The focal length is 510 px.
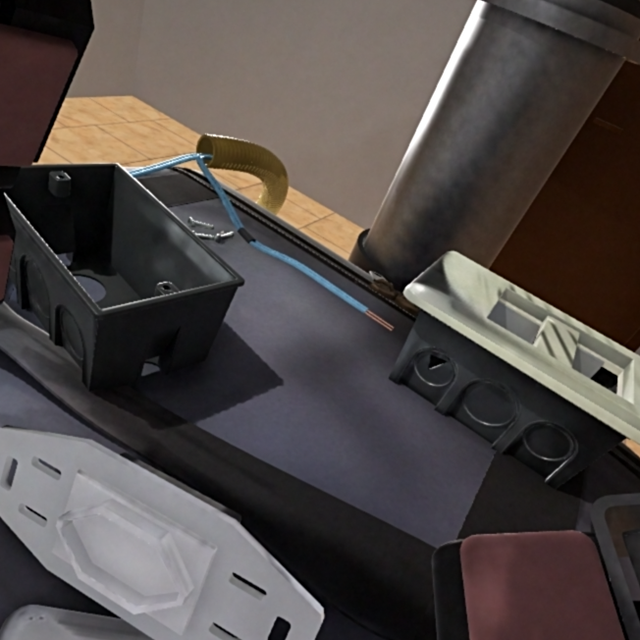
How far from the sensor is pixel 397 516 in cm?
19.5

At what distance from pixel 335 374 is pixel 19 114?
7.19 inches

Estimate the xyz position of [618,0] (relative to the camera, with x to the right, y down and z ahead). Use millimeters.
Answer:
(239, -257, 438)

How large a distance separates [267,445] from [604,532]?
0.132m

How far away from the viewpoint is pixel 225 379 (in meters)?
0.219

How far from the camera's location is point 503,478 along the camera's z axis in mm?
233

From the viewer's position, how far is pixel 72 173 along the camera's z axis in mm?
223

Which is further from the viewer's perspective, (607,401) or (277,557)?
(607,401)

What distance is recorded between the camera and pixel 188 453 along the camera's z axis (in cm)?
17.9

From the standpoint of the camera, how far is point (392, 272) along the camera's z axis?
0.600 meters

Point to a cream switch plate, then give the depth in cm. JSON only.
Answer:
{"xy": [478, 299], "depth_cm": 24.4}

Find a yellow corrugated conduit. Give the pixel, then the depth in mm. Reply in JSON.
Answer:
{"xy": [229, 148], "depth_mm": 383}

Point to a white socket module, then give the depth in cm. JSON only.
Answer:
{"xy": [171, 561], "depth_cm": 11.8}

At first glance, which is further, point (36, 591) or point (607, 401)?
point (607, 401)

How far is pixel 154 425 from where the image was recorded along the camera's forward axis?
0.598 feet

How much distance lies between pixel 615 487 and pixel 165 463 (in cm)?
22.0

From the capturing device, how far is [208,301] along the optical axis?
193mm

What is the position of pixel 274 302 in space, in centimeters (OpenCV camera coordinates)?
(-2.6, -0.9, 27.9)

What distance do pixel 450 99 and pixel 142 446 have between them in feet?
1.544

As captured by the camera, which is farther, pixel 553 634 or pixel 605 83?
pixel 605 83

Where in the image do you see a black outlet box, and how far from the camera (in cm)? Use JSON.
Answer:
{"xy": [137, 249], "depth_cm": 23.5}
